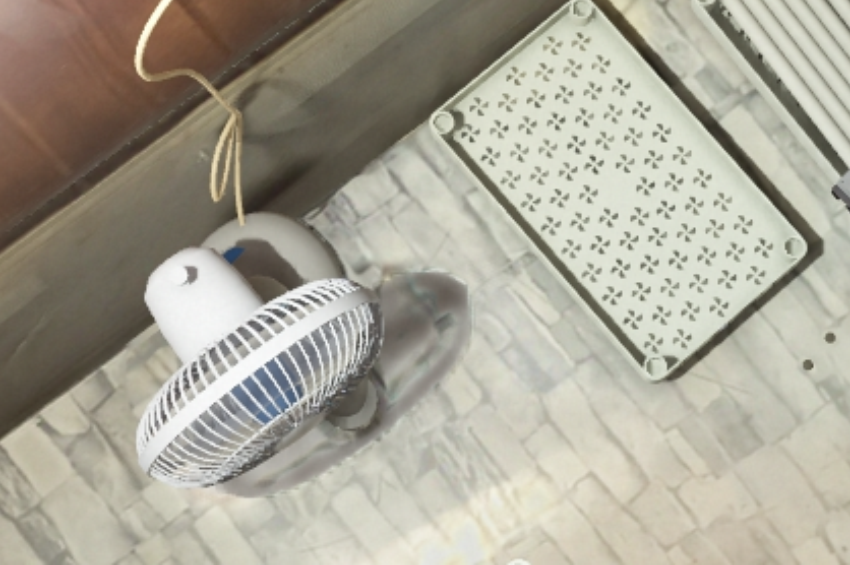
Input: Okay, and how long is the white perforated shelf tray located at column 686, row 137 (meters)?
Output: About 0.27 metres.
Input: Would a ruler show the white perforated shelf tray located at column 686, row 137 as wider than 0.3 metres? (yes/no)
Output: No.
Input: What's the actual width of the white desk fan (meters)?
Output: About 0.14 metres.
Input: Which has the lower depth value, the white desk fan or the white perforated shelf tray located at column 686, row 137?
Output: The white desk fan.
